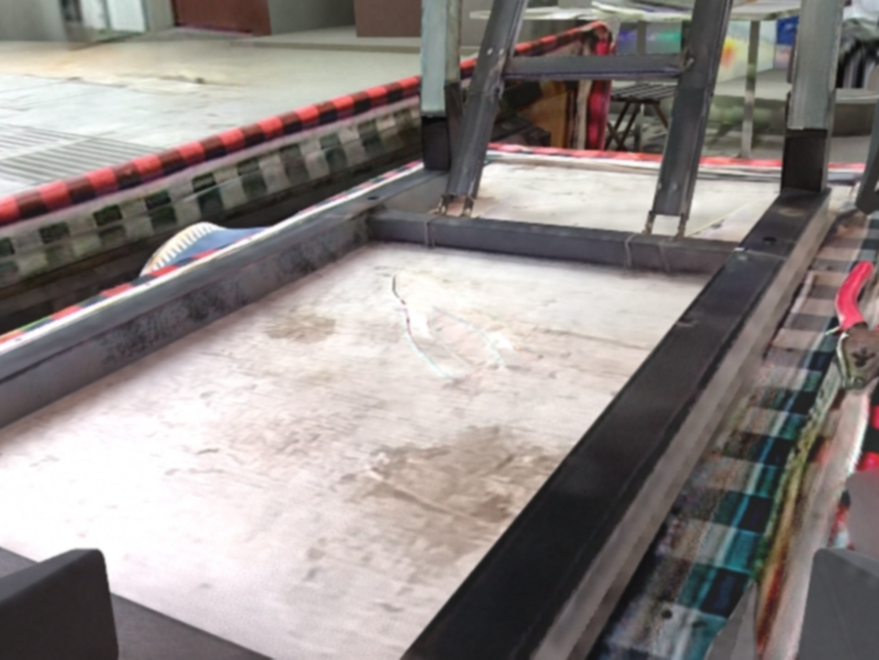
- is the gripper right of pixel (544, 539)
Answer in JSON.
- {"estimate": false}
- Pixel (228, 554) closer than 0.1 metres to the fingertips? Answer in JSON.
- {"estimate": false}
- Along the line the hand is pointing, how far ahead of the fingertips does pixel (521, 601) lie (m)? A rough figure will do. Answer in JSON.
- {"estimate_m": 0.17}
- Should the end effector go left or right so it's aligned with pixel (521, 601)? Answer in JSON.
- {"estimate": "right"}
